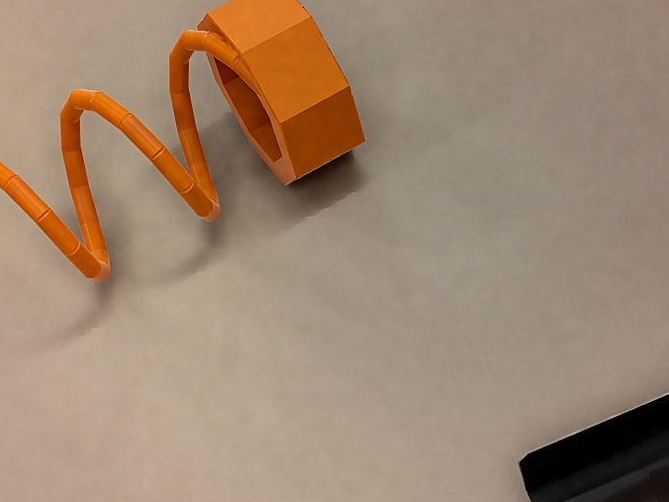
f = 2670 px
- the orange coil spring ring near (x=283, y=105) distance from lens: 51 cm
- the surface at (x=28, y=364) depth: 52 cm
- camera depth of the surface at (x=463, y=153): 53 cm
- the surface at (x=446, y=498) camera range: 48 cm
